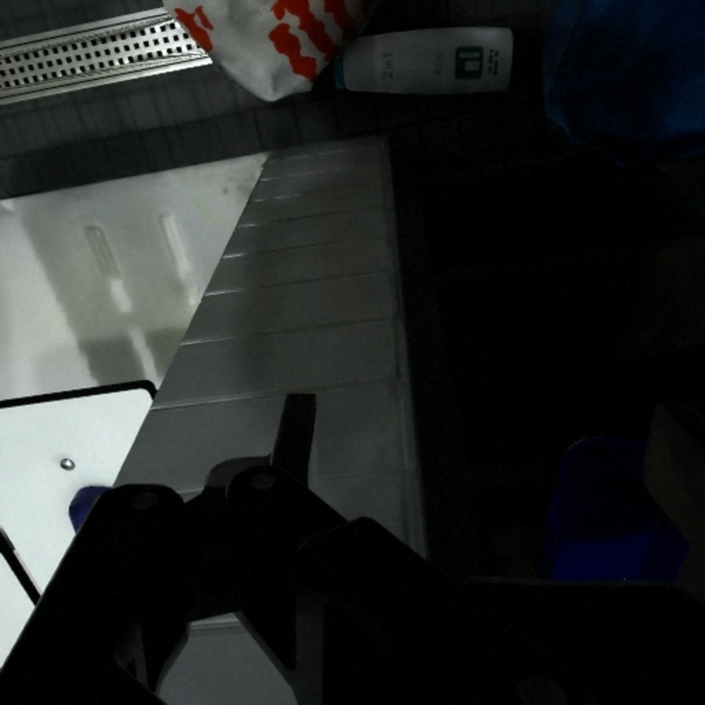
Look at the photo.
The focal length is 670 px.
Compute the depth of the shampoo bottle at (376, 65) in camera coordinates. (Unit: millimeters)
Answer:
785
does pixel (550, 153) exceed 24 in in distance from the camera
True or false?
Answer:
True
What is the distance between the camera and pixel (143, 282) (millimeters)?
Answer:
982
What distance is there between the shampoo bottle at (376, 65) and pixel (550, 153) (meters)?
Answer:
0.255
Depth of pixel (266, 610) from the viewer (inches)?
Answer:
4.6
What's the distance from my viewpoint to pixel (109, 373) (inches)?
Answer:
42.0
